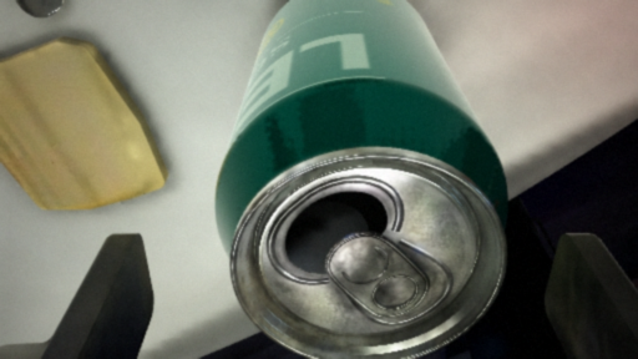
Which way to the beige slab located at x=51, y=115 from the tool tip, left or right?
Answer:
My answer: left.
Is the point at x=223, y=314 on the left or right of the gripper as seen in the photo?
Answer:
From what I can see, left.
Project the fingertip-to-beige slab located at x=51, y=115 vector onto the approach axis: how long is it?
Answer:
Roughly 0.094 meters ahead of the tips.
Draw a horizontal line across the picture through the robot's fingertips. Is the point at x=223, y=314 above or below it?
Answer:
The point at x=223, y=314 appears below the robot's fingertips in the picture.
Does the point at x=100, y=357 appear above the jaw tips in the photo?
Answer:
No.
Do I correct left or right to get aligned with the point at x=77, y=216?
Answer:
Confirmed: left.
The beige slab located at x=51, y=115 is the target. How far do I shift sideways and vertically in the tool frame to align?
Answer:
Move 0.113 meters to the left and 0.011 meters down.
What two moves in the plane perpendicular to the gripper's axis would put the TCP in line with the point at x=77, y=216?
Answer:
The alignment correction needed for the point at x=77, y=216 in the gripper's own frame is 0.118 meters to the left and 0.065 meters down.
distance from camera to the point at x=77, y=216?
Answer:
Depth: 0.248 meters.
